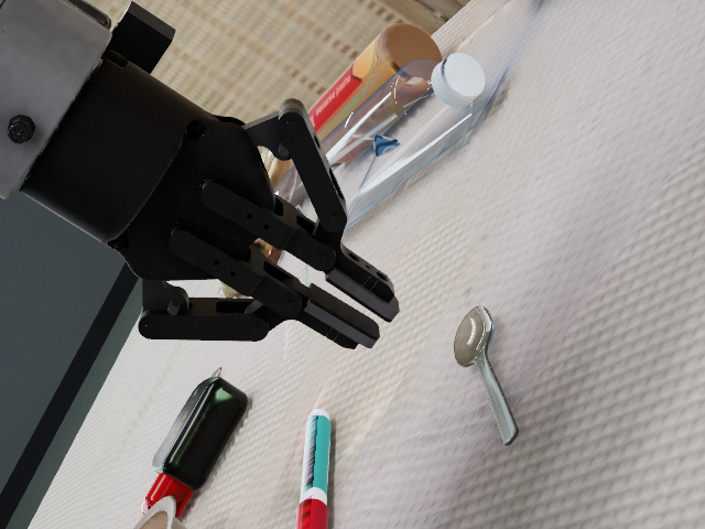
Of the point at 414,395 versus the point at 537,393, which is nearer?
the point at 537,393

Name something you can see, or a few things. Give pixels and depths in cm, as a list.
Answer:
- gray spoon (478, 338): 89.1 cm
- black bottle (219, 421): 122.9 cm

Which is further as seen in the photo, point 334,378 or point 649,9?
point 334,378

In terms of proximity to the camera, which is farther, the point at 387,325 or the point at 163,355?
the point at 163,355

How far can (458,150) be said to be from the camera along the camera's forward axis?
1.128 m

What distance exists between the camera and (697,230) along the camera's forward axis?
28.76 inches

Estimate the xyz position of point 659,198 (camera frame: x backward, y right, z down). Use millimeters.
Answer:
(-787, 137, -29)

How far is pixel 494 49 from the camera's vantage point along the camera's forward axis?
119.2 centimetres

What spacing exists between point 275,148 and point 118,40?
100 millimetres

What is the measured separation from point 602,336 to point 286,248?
14.6 centimetres

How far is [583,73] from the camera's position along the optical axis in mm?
987

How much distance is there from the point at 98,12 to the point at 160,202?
0.367ft

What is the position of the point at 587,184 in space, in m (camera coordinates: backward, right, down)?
(-0.880, 0.117, -0.040)

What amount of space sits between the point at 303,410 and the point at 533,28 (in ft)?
0.935

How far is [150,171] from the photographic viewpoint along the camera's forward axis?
0.755 meters

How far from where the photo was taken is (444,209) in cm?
108.2

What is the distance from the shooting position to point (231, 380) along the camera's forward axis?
4.384 ft

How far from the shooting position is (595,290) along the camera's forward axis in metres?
0.794
